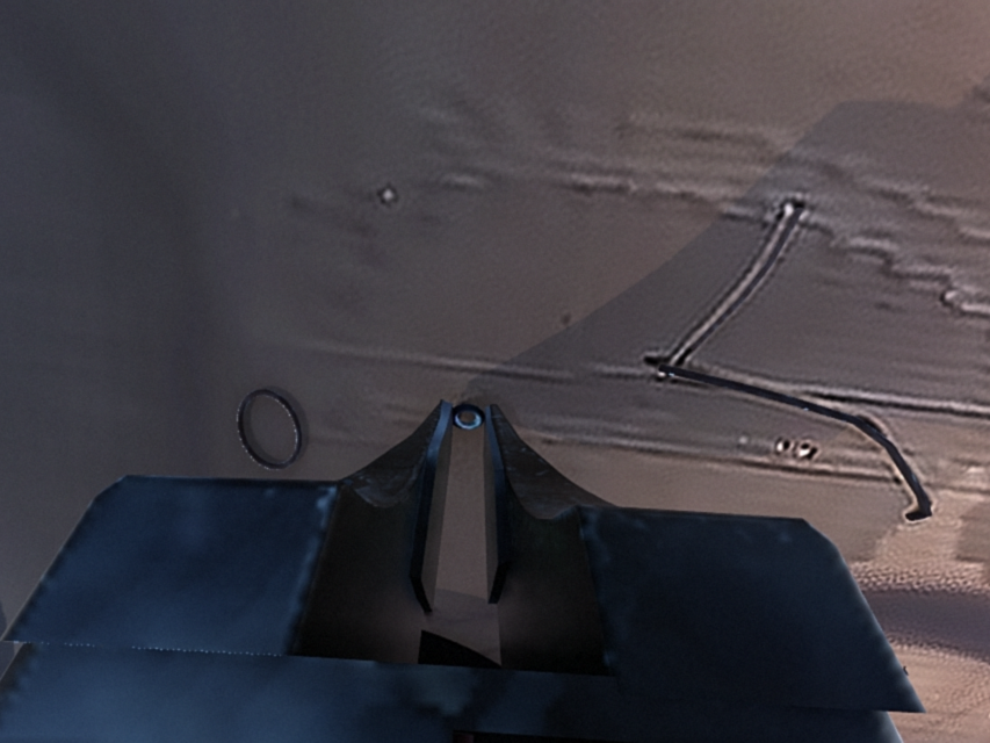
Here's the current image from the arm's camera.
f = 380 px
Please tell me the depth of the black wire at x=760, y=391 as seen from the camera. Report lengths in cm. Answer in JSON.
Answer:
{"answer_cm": 14.6}
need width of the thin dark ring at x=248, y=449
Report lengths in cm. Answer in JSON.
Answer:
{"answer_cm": 2.6}
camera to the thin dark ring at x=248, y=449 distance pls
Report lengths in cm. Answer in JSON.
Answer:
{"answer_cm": 15.8}
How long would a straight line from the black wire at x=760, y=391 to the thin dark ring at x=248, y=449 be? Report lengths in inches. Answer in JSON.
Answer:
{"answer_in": 8.1}
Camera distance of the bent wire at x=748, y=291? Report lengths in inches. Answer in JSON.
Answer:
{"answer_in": 5.5}
